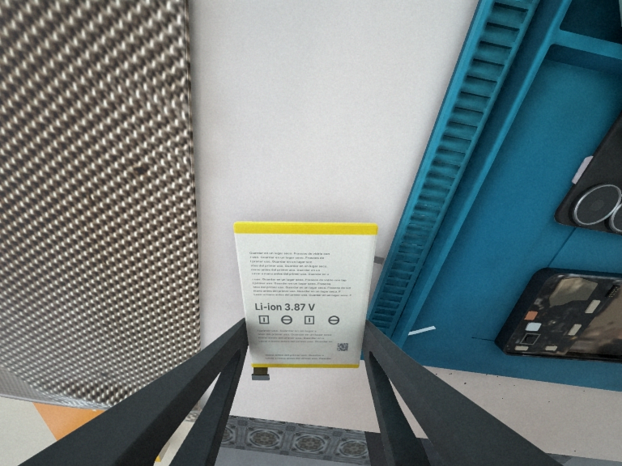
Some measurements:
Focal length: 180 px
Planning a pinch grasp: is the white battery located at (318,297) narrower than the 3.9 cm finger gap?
no

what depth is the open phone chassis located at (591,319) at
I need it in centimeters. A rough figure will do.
13 cm

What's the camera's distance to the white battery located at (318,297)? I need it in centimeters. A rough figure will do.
9 cm

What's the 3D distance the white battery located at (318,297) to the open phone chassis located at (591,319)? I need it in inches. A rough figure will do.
8 in

